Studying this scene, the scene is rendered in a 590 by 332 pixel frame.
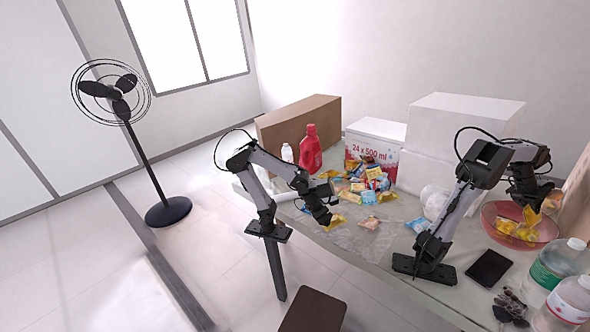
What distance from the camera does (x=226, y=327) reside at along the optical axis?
1232mm

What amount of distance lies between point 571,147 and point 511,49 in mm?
848

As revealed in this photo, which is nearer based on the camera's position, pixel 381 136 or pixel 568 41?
pixel 381 136

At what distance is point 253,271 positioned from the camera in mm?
1505

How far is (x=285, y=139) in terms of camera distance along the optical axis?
55.01 inches

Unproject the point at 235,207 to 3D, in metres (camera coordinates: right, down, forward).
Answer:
(-0.523, 0.367, 2.072)

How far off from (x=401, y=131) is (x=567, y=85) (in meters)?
1.401

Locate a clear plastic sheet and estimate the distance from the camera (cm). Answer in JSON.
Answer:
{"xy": [345, 239], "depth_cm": 98.5}

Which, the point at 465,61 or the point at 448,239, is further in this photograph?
the point at 465,61

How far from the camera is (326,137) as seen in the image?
5.432ft

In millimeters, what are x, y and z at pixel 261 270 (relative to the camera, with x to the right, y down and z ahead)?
(-213, 668, 1503)

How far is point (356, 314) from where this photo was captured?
4.016ft

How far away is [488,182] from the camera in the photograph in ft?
2.141

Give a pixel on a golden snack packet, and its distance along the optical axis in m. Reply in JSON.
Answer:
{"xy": [532, 218], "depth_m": 0.831}

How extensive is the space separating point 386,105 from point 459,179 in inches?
79.15

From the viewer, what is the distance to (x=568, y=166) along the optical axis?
1.785 meters

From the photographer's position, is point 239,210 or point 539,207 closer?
point 539,207

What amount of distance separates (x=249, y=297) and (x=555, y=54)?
253.2 cm

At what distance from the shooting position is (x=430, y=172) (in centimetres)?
107.7
